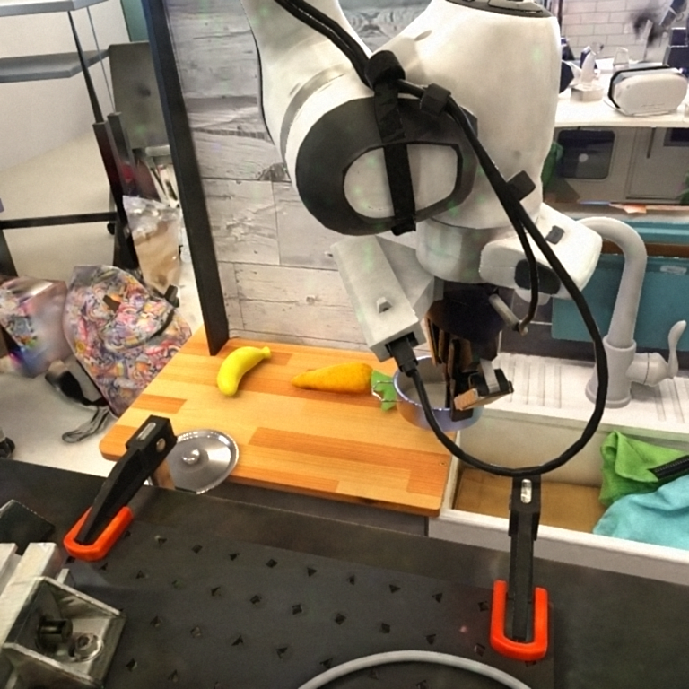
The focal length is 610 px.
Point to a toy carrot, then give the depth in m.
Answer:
[338,382], 0.729 m

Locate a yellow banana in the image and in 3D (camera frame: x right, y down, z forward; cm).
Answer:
(232, 361), at (-14.1, 2.2, 76.7)

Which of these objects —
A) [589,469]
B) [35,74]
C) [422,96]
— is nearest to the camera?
[422,96]

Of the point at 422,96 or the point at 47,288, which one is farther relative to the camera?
the point at 47,288

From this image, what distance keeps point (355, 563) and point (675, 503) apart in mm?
394

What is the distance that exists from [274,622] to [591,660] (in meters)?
0.17

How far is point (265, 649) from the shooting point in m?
0.33

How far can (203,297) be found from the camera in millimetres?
787

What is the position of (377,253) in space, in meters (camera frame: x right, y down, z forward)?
(0.025, -0.070, 0.467)

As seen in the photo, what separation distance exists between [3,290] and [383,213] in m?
1.79

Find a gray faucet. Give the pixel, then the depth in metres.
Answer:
(629, 239), 0.592 metres

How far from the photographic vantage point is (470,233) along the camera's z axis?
40.9 centimetres

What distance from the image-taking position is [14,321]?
174.0 cm

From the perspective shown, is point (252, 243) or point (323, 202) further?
point (252, 243)

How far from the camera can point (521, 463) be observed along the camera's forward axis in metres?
0.74

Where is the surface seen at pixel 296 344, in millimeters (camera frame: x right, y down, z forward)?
(-66, 1, 842)

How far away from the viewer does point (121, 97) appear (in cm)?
208.5

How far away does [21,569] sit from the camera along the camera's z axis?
333mm

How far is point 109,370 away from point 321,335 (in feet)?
3.37

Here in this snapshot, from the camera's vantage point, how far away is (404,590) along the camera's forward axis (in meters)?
0.35

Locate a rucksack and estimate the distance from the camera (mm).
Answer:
(120, 312), 1754 mm
